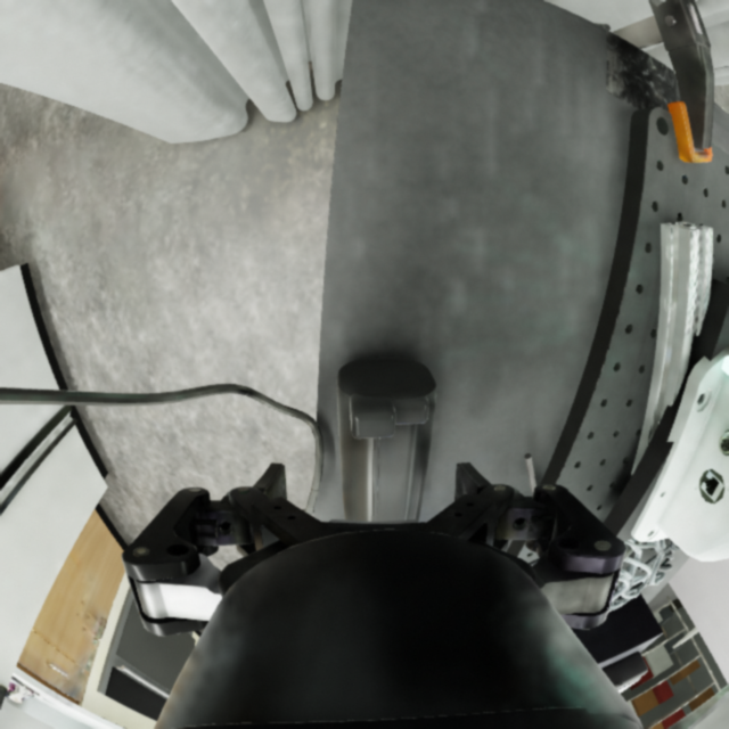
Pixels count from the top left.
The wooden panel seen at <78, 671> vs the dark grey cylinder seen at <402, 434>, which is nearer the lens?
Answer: The dark grey cylinder
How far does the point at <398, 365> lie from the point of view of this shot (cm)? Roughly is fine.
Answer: 18 centimetres
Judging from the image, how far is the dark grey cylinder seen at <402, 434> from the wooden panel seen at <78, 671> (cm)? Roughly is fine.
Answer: 158 centimetres
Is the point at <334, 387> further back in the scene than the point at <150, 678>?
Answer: No
